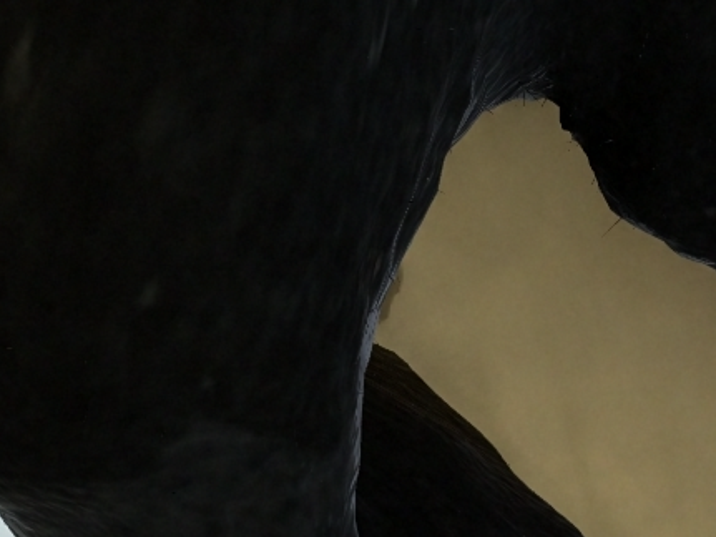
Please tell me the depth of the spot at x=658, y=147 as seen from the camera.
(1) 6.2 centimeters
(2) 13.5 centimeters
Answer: (2)
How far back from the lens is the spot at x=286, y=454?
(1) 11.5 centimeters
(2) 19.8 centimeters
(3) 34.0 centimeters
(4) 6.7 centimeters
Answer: (1)
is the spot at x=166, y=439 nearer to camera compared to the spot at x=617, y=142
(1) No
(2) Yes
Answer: (2)
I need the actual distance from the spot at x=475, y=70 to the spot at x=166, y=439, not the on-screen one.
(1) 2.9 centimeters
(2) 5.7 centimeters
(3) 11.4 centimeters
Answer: (1)
